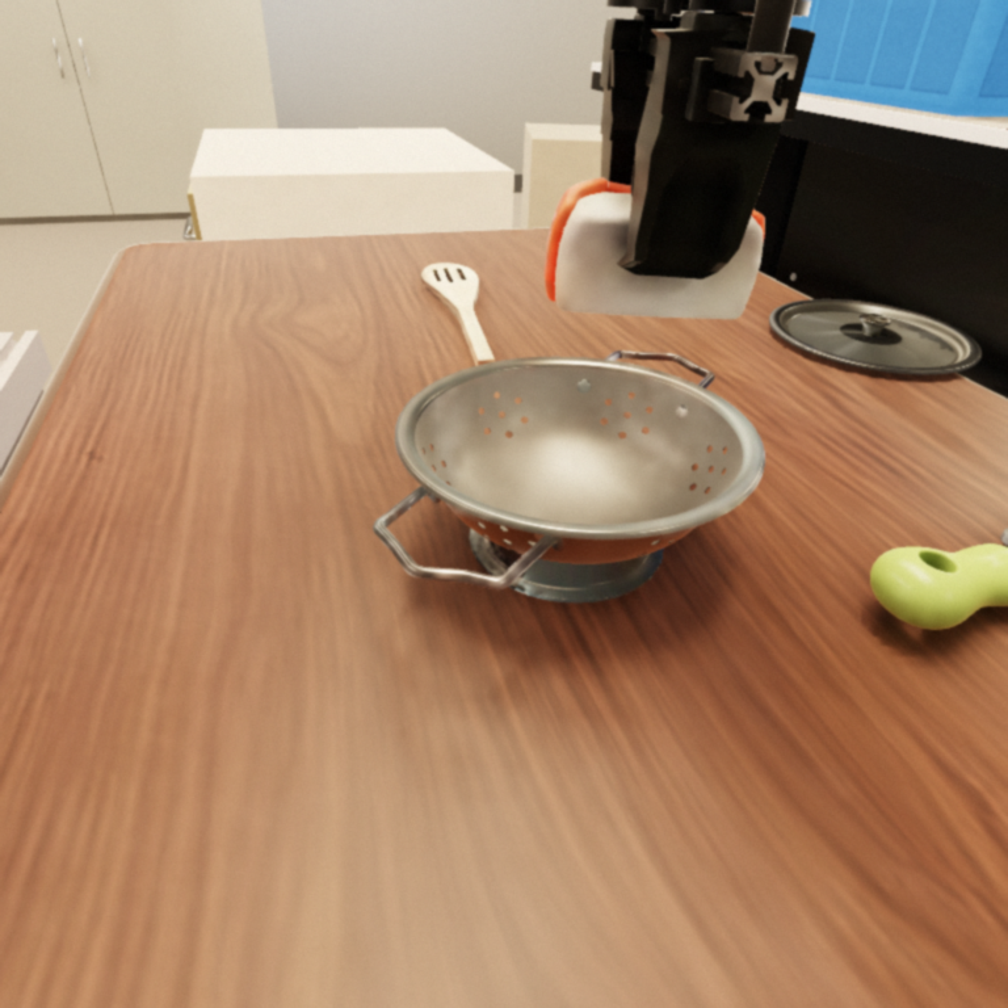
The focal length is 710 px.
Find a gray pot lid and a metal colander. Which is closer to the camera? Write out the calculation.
Gray pot lid: pixel (936, 352), depth: about 34.4 cm
Metal colander: pixel (596, 500), depth: about 21.5 cm
Compare the depths: 21.5 < 34.4
Closer to the camera: metal colander
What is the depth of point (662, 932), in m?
0.122
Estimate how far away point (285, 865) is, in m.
0.129
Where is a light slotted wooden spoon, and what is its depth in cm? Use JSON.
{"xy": [453, 293], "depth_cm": 37.9}
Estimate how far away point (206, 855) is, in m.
0.130
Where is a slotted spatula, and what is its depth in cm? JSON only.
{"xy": [915, 579], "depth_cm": 17.3}
